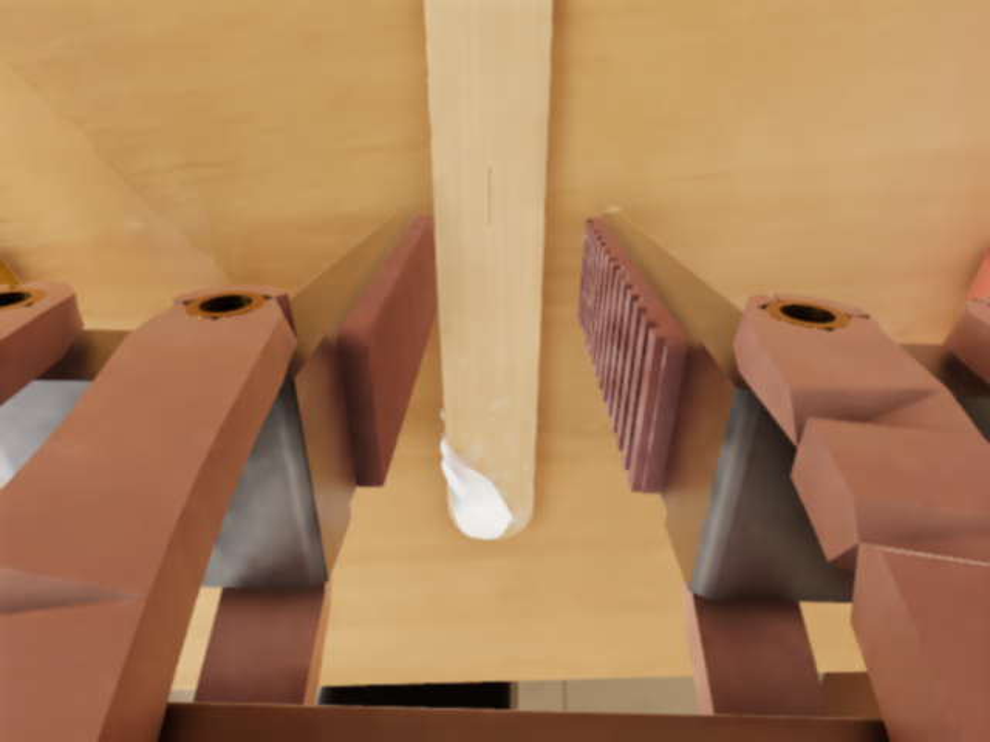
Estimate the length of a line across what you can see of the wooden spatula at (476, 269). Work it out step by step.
Physical size: about 2.6 cm
Edge pixels: (438, 269), (542, 269)
Size in the image = 542 - 438 = 104 px
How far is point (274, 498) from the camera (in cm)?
4.8
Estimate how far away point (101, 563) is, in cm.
2.1
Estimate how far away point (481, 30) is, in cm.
11.5
